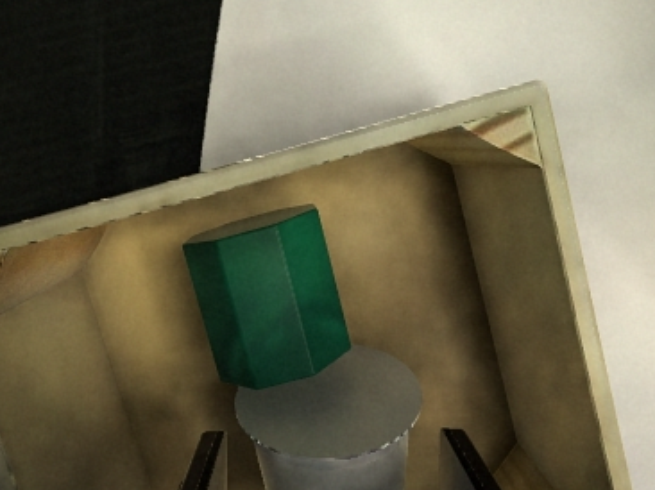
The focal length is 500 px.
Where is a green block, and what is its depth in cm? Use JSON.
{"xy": [285, 254], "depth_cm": 12.0}
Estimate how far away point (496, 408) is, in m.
0.163
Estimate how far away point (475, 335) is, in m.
0.160
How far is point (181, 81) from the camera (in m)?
0.895
